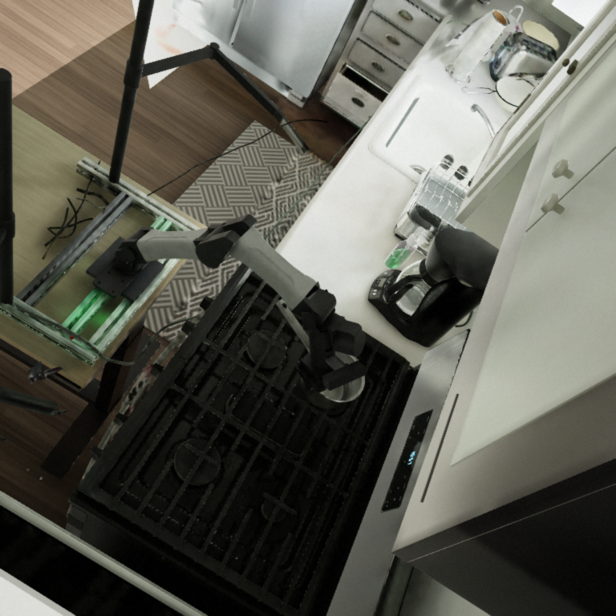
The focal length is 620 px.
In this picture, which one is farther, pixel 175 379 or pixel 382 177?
pixel 382 177

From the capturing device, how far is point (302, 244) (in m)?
1.851

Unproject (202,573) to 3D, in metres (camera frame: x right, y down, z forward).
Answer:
(-0.218, 0.549, 1.278)

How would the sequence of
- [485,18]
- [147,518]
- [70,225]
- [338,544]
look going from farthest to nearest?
[485,18]
[70,225]
[338,544]
[147,518]

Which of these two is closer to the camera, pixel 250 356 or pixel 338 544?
pixel 338 544

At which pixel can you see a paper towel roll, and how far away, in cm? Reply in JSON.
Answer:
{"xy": [480, 42], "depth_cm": 253.5}

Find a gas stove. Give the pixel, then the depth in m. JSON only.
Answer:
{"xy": [310, 593], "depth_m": 1.306}

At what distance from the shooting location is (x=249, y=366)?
1.529 metres

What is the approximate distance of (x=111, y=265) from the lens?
1556 millimetres

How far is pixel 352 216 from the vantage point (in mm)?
1992

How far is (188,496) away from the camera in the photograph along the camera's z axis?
4.513 feet

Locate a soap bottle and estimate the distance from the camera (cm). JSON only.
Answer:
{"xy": [393, 258], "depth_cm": 189.3}

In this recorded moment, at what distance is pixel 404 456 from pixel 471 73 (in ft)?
6.591

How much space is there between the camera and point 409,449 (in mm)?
1381

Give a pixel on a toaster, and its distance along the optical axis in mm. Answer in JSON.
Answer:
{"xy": [508, 58], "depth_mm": 2699}

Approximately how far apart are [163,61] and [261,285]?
0.605m

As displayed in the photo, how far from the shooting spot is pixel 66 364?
4.769 feet

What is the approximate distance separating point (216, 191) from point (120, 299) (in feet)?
5.119

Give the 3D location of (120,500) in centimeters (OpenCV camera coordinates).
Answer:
(-39.0, 40.2, 129.1)

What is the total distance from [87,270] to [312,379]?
63.4 centimetres

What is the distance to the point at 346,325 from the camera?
51.04 inches
